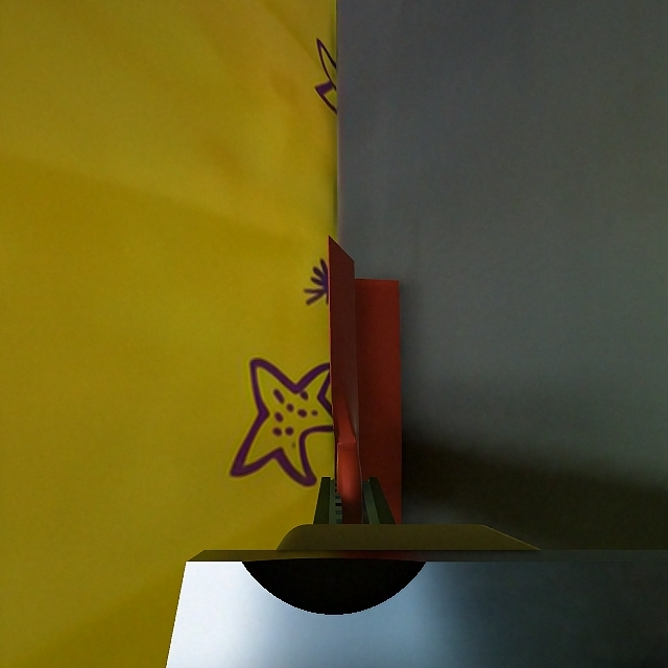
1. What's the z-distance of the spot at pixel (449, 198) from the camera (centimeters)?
16.3 cm
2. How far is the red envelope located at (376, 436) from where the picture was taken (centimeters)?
17.6 cm
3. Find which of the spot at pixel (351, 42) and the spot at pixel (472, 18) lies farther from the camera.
The spot at pixel (351, 42)
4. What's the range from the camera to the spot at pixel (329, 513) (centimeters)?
8.3 cm
